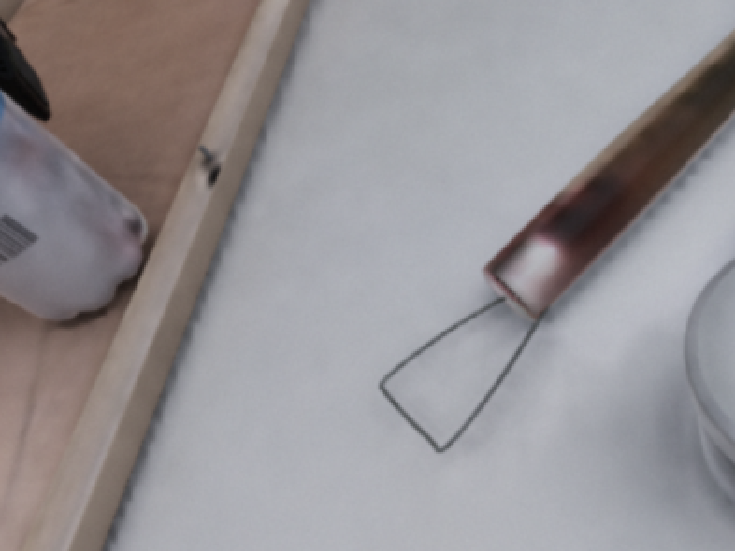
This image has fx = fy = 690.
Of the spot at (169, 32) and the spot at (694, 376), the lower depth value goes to the spot at (694, 376).
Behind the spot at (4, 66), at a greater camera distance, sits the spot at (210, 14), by 13.2 cm.
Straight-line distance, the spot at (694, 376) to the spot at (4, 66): 28.9 cm.
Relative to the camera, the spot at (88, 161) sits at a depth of 39.9 cm.
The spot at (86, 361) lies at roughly 30.6 cm from the camera.
